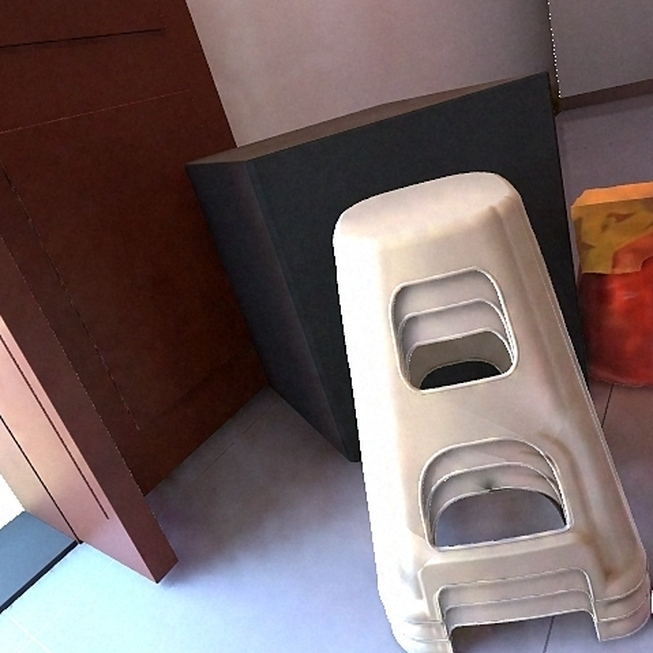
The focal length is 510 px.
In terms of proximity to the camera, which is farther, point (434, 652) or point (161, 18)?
point (161, 18)

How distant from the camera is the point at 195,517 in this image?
1.059 meters

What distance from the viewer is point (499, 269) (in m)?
0.497

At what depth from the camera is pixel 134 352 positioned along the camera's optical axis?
1088 mm

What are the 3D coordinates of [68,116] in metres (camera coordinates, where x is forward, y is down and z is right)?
(0.957, -0.400, -0.484)

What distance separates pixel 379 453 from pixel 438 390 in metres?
0.108

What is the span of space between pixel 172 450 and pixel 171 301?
331 mm

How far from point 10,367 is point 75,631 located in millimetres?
460

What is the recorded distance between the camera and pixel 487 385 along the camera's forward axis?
1.757 feet

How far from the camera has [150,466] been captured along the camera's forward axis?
3.760 feet

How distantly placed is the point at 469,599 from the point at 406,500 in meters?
0.153

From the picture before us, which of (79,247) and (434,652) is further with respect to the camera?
(79,247)

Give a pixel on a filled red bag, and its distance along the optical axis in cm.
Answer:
[641,252], 82.1 cm

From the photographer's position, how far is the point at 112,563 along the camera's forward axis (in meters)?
1.019

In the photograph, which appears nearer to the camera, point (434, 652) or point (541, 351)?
point (541, 351)

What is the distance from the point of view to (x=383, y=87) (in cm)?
189.7

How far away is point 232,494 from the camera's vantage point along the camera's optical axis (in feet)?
3.558

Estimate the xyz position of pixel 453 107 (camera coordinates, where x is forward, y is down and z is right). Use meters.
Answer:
(0.763, -0.346, 0.200)
